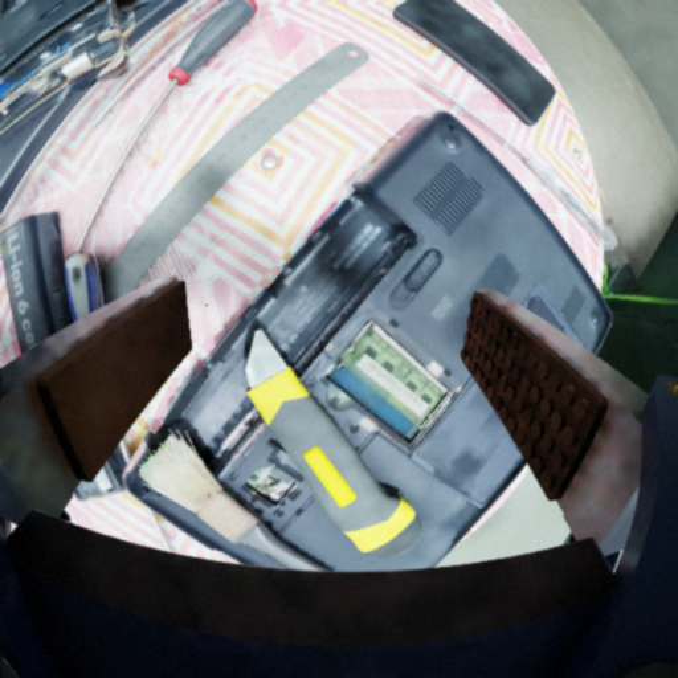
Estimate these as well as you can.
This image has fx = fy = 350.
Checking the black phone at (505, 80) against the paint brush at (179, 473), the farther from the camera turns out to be the black phone.
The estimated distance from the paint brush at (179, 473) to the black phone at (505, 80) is 38.5 centimeters.
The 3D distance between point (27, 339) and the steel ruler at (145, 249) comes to 10.6 centimeters.
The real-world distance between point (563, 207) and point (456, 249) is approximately 14.9 centimeters.
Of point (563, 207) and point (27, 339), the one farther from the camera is point (563, 207).
